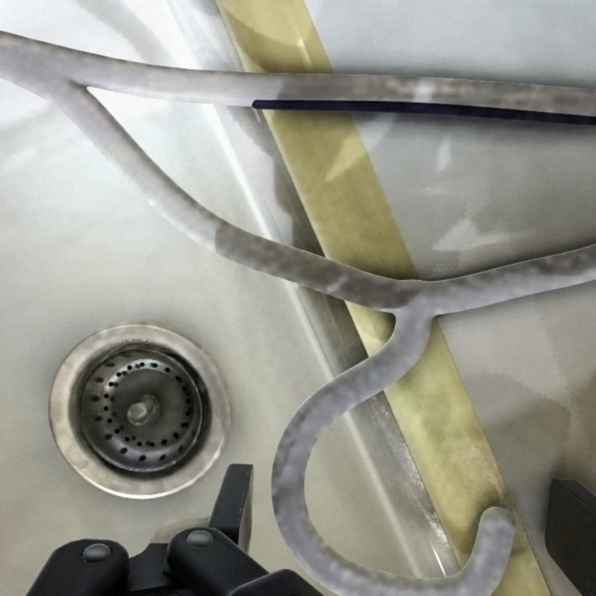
To center on point 25,462, the arm must translate left.
The up/down offset of point 46,230 from the tool axis, in the gripper frame, is 3.1 inches up.
In the comparison of the sink drain strainer and point 279,383, the gripper's nearest is point 279,383.
In the photo, point 46,230 is found to the left of the gripper.
